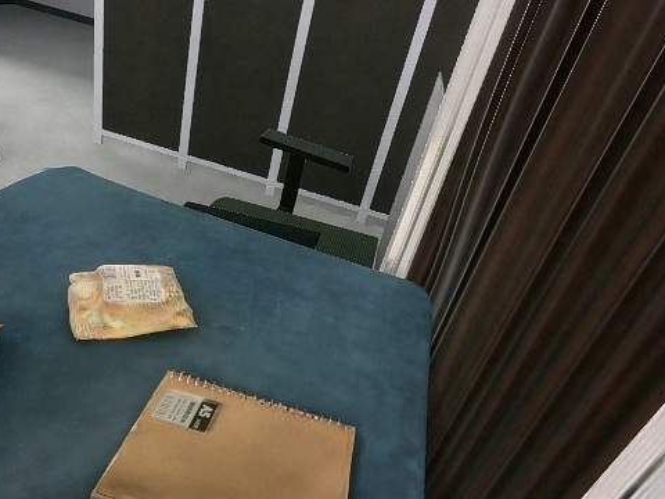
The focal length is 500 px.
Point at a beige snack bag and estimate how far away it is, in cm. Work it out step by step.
Location: (129, 298)
Edge pixels: (69, 304), (183, 296)
Span in pixels = sqrt((183 - 69)**2 + (304 - 296)**2) = 114 px
Actual span ~ 12.9 cm
Depth = focal length * actual span / span in pixels = 500 * 12.9 / 114 = 56.6 cm
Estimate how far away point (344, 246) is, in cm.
147.1
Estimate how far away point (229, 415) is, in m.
0.49
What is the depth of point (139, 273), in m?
0.61
